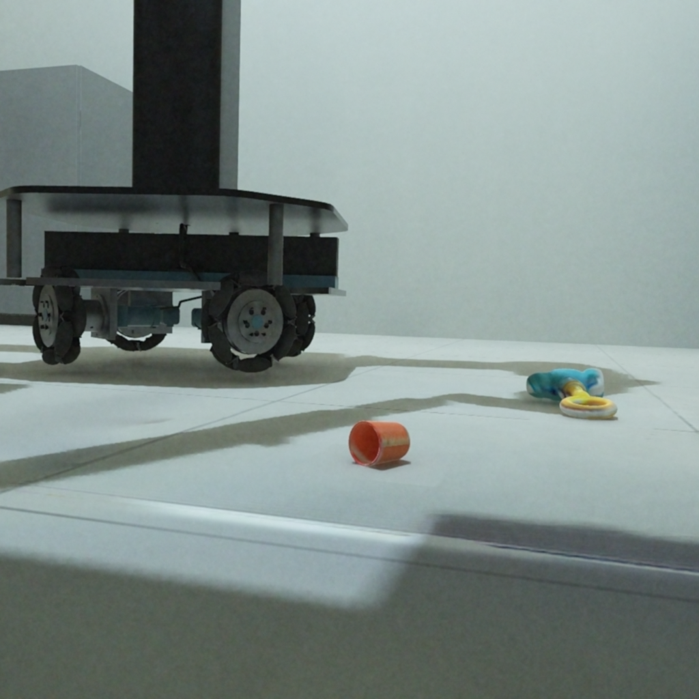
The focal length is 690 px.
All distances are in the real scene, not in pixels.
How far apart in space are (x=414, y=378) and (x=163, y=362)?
0.473 metres

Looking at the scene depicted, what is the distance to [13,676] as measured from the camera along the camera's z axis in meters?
0.213

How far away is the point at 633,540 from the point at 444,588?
0.127m

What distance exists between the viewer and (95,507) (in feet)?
1.268

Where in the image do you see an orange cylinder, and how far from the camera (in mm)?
[375,450], 528 mm

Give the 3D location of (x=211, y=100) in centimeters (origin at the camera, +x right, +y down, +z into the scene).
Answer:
(-21.4, -38.5, 107.4)

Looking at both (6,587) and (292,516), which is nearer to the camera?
(6,587)

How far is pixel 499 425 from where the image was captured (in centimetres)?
69.4

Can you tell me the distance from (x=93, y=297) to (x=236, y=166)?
33.0 cm

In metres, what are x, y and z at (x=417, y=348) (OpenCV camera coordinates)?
(0.186, -0.003, 1.898)

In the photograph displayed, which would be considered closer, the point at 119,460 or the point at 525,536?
the point at 525,536

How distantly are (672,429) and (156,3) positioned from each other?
0.950 meters

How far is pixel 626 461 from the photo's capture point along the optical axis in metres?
0.544

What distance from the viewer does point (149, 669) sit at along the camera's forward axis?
219mm

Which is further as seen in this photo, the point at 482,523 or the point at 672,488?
the point at 672,488

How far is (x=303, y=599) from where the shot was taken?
27.5 cm

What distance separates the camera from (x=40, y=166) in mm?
2409

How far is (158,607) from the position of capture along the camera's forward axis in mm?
264
